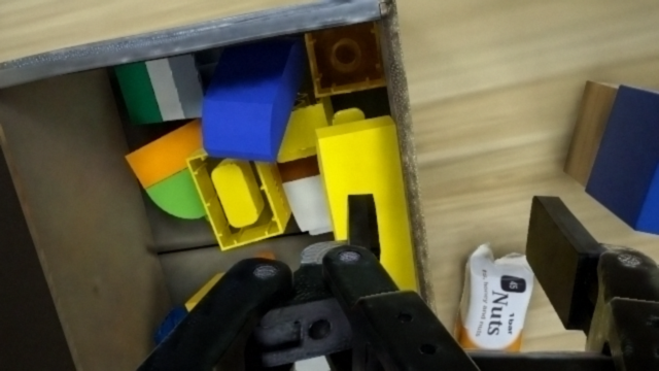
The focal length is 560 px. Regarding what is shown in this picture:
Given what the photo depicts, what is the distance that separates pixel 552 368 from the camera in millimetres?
93

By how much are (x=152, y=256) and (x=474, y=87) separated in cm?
20.8

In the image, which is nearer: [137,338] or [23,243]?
[23,243]

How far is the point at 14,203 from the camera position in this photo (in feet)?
0.721

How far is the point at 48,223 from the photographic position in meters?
0.238

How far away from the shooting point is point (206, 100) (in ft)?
0.774

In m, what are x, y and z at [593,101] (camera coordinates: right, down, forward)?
(0.134, -0.043, 0.284)

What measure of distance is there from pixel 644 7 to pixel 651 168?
12.1 centimetres

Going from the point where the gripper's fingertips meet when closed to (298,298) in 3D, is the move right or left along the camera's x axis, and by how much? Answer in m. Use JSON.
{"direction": "left", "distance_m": 0.043}

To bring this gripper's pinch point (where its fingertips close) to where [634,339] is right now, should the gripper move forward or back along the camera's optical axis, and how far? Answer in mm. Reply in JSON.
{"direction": "back", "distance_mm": 81}

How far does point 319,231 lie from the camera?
305 mm

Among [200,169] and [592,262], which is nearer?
[592,262]

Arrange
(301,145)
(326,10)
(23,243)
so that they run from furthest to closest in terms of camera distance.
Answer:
1. (301,145)
2. (23,243)
3. (326,10)

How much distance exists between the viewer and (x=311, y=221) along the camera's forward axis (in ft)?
0.973

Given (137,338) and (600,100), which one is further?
(137,338)

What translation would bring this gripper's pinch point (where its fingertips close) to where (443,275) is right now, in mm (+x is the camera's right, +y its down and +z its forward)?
(32, 43, 162)

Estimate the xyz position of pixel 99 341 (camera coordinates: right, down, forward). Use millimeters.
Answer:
(-109, 74, 264)

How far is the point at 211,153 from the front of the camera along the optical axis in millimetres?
242

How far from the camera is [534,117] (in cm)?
30.4

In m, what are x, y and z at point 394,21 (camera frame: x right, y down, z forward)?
(0.023, -0.057, 0.193)

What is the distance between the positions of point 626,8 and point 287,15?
0.634 feet

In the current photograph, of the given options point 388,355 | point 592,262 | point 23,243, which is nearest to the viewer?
point 388,355

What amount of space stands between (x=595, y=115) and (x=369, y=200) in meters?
0.175

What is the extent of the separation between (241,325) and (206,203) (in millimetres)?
168

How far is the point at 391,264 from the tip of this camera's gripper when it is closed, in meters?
0.088

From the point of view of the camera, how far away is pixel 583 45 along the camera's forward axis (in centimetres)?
29.2

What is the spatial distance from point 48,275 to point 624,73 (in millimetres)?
296
